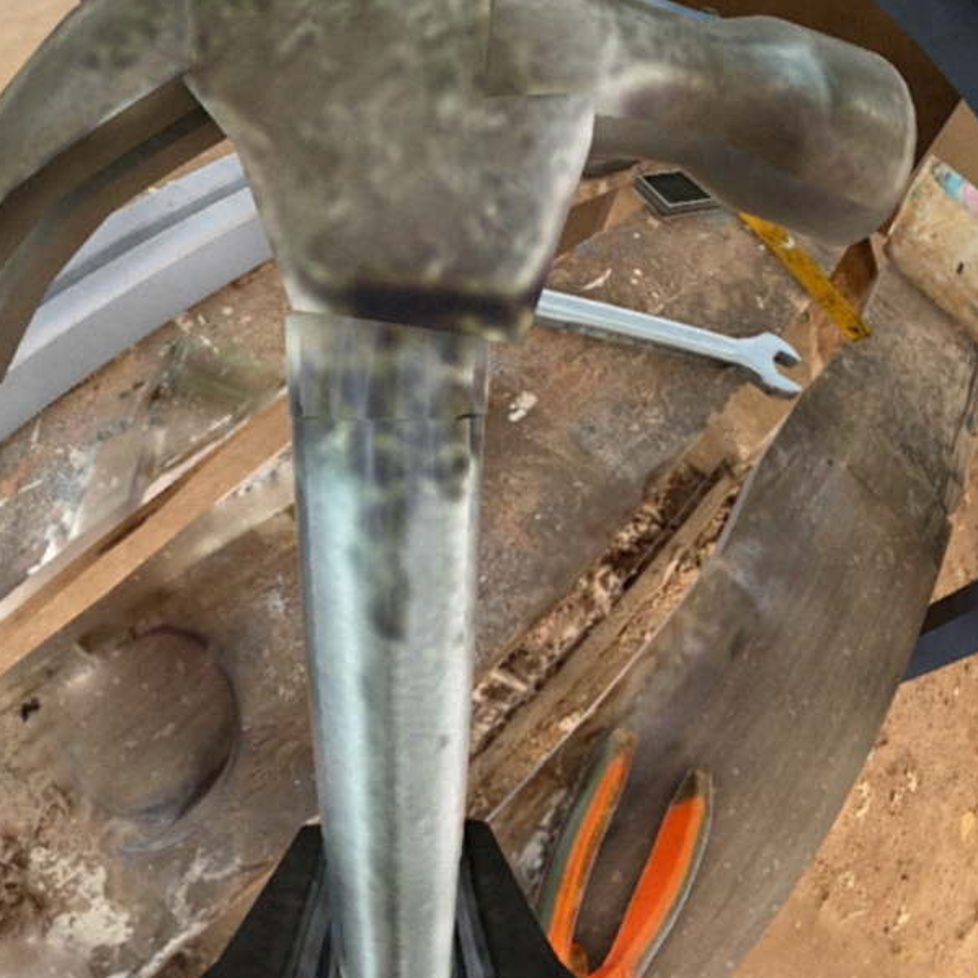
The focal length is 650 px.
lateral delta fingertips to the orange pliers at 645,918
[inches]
right: 3.9 in
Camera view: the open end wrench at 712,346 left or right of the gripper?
right
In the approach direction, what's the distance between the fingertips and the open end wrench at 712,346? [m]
0.311 m
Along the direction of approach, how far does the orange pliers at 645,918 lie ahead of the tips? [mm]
64 mm
